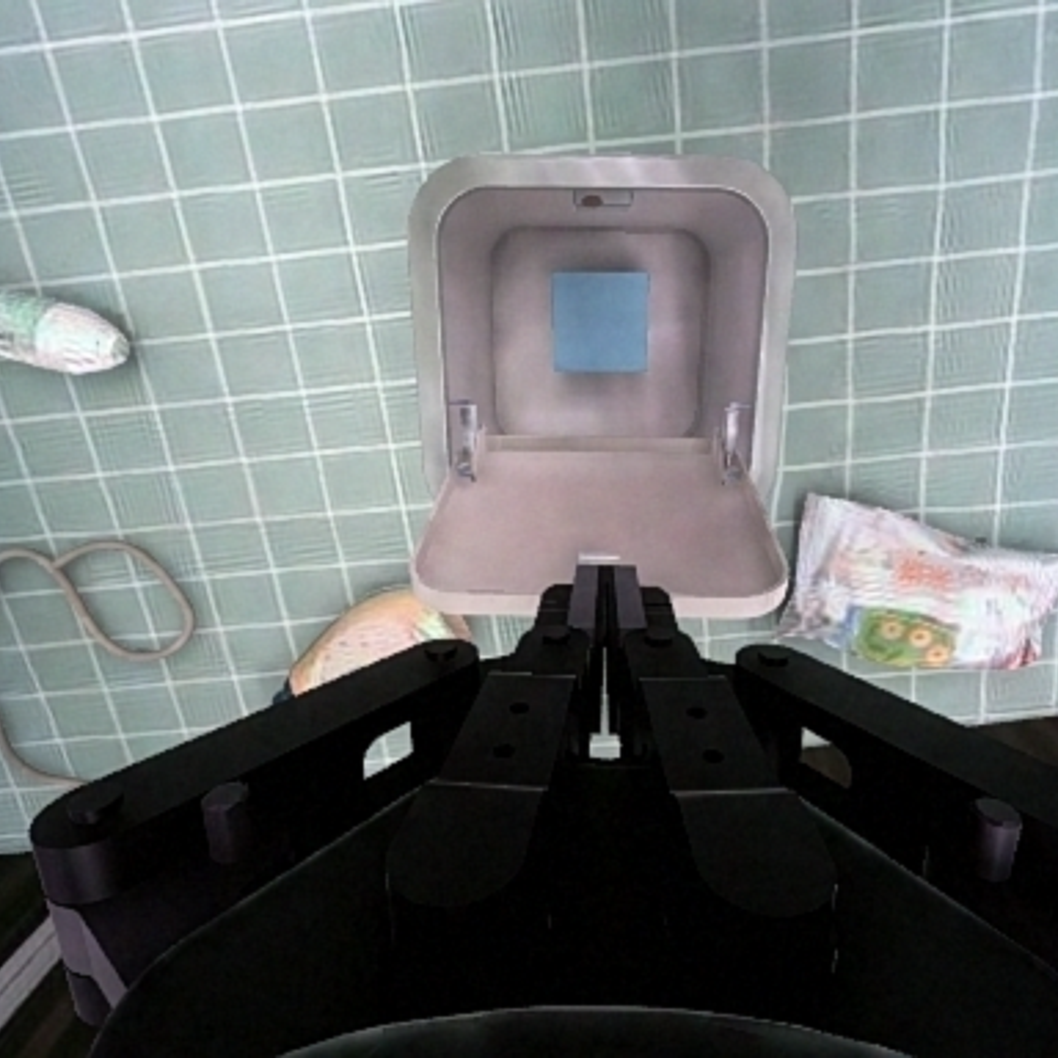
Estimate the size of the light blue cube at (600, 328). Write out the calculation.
True span ≈ 5.0 cm
Endpoints: (600, 273), (600, 371)
Span in pixels = 371 − 273 = 98 px
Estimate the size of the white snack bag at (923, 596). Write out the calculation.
True span ≈ 17.1 cm
Endpoints: (796, 565), (1043, 626)
Span in pixels = √((1043 − 796)² + (626 − 565)²) = 254 px
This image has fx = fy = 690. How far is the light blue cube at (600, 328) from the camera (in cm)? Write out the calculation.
Distance from the camera = focal length × true span ÷ span in pixels = 690 × 5.0 ÷ 98 = 35.2 cm
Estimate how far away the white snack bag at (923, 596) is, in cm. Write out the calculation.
Distance from the camera = focal length × true span ÷ span in pixels = 690 × 17.1 ÷ 254 = 46.5 cm
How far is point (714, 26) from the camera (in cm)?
36.9
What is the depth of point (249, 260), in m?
0.408
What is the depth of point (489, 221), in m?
0.353
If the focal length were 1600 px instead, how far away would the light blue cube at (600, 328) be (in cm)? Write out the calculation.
Distance from the camera = focal length × true span ÷ span in pixels = 1600 × 5.0 ÷ 98 = 81.6 cm
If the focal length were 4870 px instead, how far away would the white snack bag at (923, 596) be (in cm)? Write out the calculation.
Distance from the camera = focal length × true span ÷ span in pixels = 4870 × 17.1 ÷ 254 = 327.9 cm
